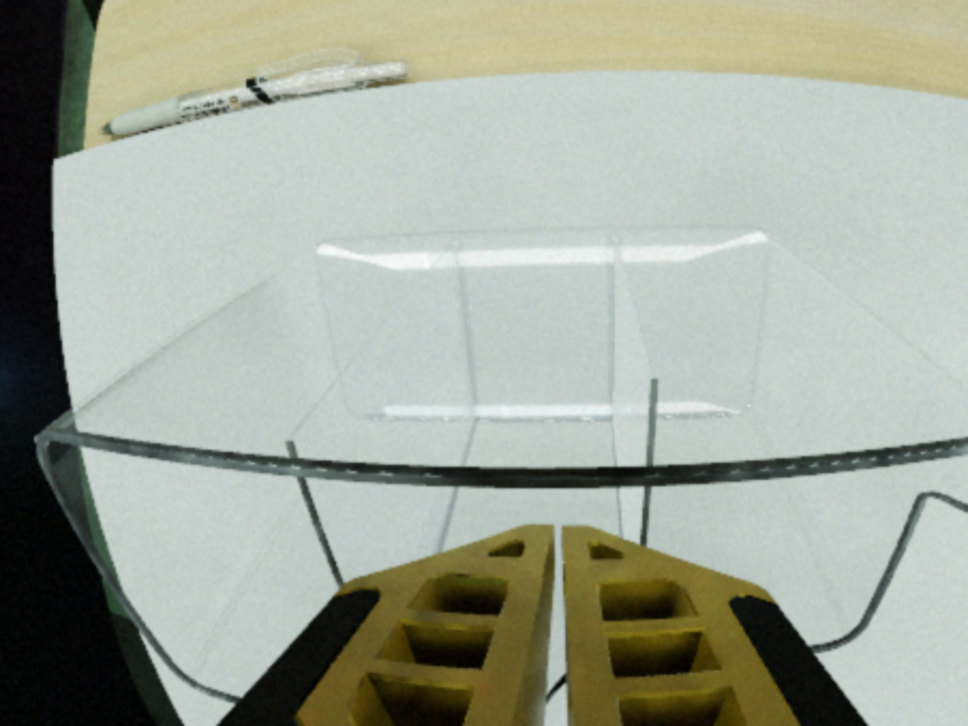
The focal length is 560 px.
Which direction and how far sideways to align the fingertips with the white pen at column 307, row 84? -> Left by 8.7 cm.
What distance along the pointing axis separates the jaws from the white pen at column 307, row 84? -> About 11.2 cm.
